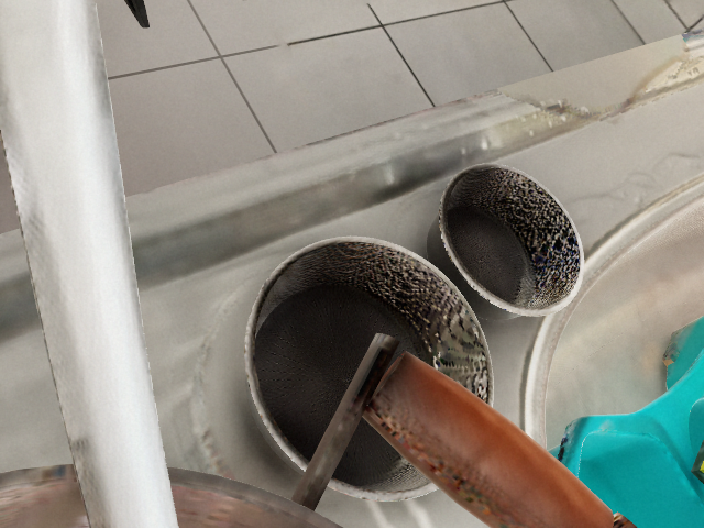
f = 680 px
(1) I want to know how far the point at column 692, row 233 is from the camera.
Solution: 47.0 centimeters.
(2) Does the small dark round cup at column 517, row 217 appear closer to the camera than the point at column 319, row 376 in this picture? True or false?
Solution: False.
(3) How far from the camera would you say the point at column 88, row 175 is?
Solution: 12.9 centimeters.
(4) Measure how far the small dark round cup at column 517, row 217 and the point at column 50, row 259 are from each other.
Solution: 21.0 centimeters.
